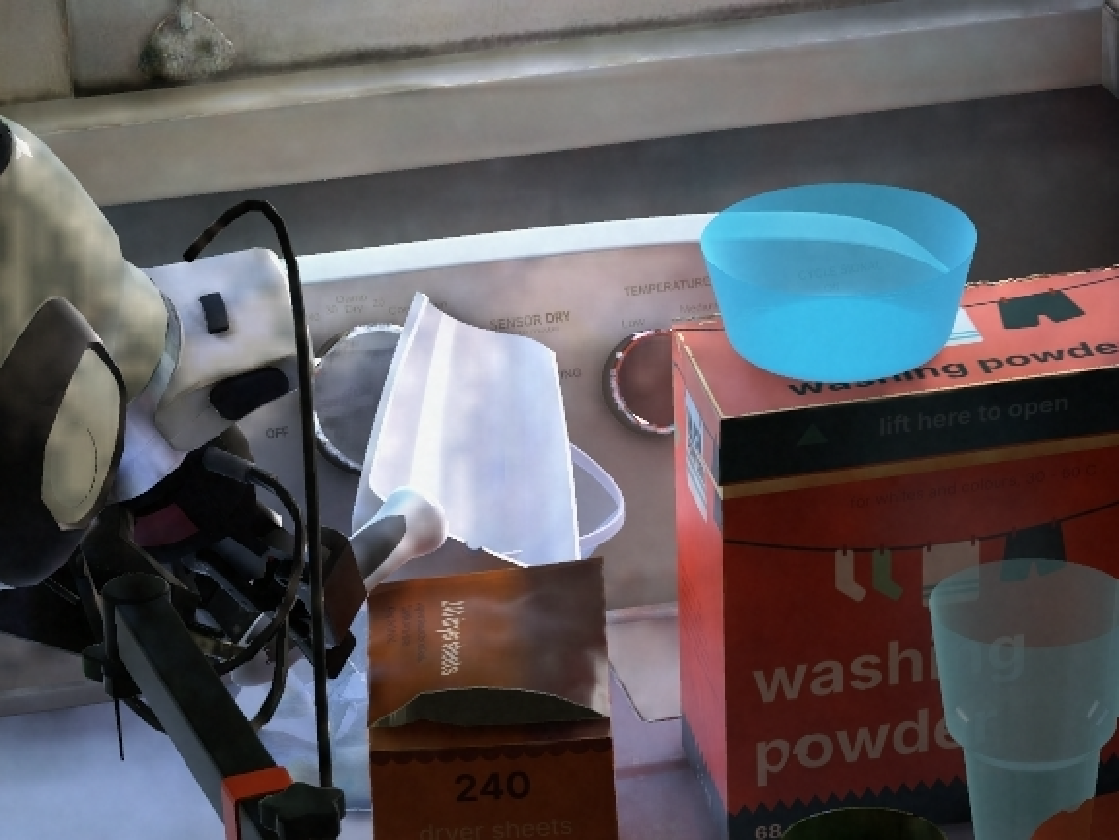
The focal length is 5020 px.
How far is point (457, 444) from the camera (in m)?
2.37
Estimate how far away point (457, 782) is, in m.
2.06
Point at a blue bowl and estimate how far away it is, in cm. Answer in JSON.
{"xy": [799, 314], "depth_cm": 212.7}
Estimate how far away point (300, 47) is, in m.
2.67
